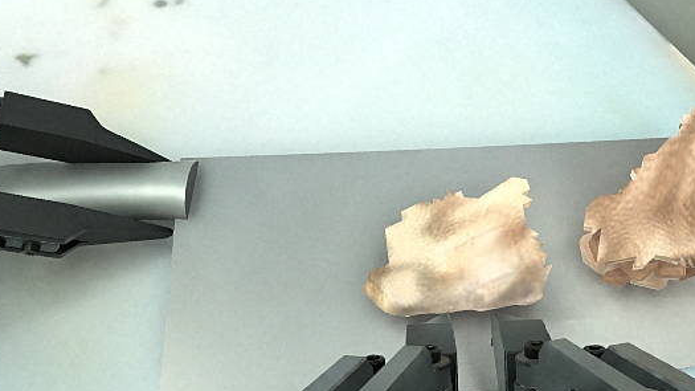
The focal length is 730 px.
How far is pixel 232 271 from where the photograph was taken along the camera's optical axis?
26.2 cm

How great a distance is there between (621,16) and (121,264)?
236 mm

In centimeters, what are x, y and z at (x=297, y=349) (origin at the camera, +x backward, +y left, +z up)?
(-24.7, 1.6, -5.1)

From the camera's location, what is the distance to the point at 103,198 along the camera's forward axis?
0.273m

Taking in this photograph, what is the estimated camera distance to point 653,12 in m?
0.338

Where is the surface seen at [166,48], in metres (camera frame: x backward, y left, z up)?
(-0.343, 0.079, 0.065)

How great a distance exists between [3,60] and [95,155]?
0.347 ft

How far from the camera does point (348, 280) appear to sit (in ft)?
0.835

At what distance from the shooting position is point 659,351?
0.753 ft

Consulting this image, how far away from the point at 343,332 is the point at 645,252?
10.1cm

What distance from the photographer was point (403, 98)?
310 mm

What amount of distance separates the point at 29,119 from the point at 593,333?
201mm

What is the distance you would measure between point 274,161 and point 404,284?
2.96 inches

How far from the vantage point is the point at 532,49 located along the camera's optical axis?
318mm

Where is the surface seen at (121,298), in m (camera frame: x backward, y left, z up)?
(-0.271, 0.078, -0.037)

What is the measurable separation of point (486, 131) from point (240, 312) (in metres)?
0.120

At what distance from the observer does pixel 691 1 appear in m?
0.339

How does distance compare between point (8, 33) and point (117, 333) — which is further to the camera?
point (8, 33)

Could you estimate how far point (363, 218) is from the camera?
0.264 meters
